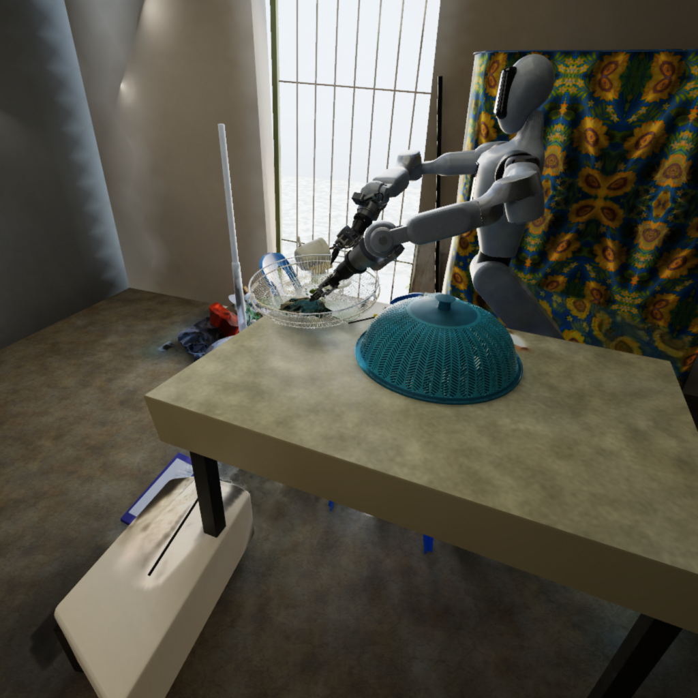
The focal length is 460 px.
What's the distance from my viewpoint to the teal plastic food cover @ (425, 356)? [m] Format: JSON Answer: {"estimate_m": 1.14}
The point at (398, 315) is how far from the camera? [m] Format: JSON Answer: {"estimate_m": 1.25}
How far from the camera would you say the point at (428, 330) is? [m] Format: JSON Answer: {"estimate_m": 1.18}
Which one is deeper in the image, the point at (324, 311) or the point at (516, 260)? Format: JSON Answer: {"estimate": "point at (516, 260)"}
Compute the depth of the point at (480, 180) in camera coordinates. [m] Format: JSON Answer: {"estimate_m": 1.56}
